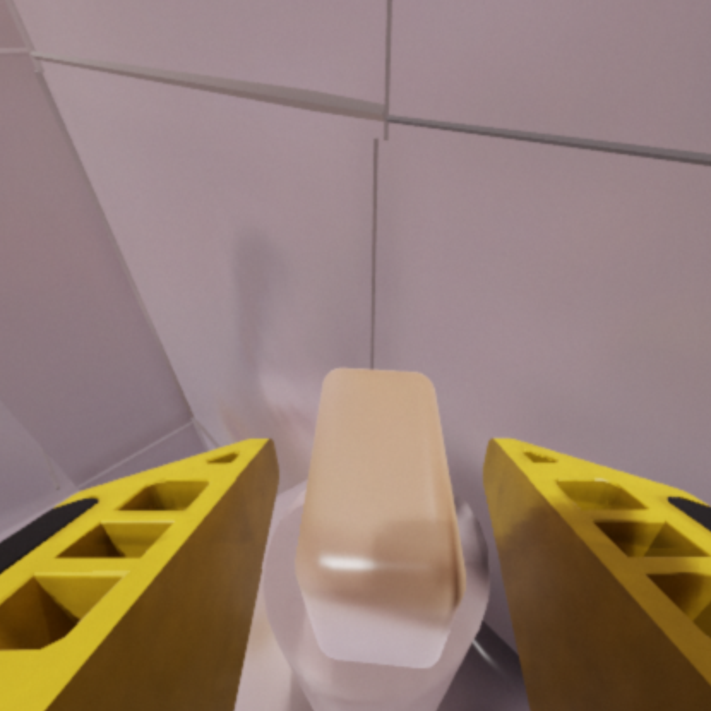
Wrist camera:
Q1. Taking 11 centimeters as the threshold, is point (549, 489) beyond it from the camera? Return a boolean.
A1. false

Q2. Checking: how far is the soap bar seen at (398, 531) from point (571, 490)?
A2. Somewhere around 3.3 centimeters.

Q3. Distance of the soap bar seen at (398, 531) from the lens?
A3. It's roughly 6.9 centimeters from the lens.

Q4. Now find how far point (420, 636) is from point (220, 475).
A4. They're about 5.0 centimeters apart.

